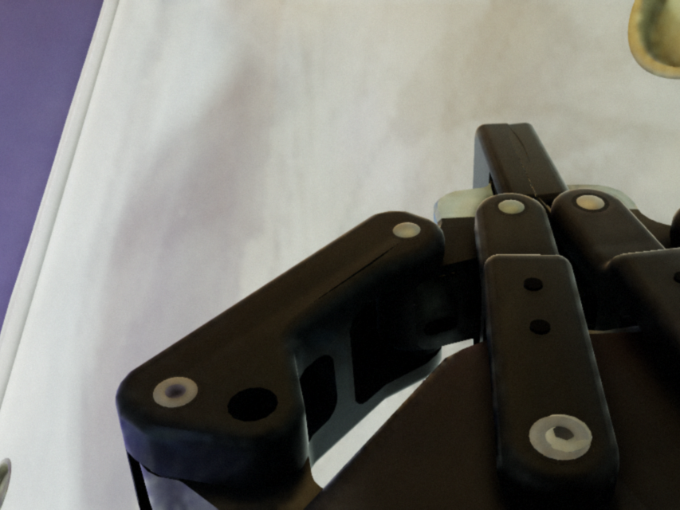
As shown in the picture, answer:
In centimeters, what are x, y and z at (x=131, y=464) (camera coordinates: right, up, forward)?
(-2.6, -2.6, 9.8)

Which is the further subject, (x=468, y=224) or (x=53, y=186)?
(x=53, y=186)

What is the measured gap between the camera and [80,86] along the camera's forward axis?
0.913 metres

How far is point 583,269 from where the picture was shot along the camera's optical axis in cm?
11.6

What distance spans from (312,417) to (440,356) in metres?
0.028

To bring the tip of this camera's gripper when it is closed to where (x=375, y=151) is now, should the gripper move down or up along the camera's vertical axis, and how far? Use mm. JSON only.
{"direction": "up", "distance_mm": 27}

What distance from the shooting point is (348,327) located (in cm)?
11.1

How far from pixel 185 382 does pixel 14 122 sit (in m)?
0.840

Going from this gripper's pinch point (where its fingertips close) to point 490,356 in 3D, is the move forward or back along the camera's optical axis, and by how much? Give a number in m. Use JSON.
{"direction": "back", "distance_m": 0.081}

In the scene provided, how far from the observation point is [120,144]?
71.1 centimetres

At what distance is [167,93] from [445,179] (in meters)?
0.420

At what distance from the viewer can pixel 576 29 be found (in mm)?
270

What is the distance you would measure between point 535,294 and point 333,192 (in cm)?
26.9

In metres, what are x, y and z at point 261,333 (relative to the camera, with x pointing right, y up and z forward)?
(-0.010, -0.010, 0.100)

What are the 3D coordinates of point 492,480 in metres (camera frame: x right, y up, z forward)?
(0.016, -0.023, 0.079)

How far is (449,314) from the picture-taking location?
126mm

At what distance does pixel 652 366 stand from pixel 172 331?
0.378m

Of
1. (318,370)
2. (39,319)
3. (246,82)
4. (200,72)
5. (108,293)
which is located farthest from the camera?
(39,319)

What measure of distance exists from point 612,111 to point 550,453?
191 millimetres

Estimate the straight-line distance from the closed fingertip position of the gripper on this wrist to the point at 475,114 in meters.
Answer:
0.132

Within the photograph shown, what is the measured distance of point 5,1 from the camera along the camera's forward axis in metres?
0.918

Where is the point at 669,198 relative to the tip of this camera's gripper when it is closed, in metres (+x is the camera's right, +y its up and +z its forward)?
(0.055, -0.004, 0.039)

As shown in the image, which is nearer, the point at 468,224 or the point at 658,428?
the point at 658,428

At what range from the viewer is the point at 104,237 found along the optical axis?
63.1 cm

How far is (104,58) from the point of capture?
93.6 centimetres

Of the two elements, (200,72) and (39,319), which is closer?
(200,72)

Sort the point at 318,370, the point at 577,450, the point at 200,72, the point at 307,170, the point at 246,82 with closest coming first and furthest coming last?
the point at 577,450
the point at 318,370
the point at 307,170
the point at 246,82
the point at 200,72
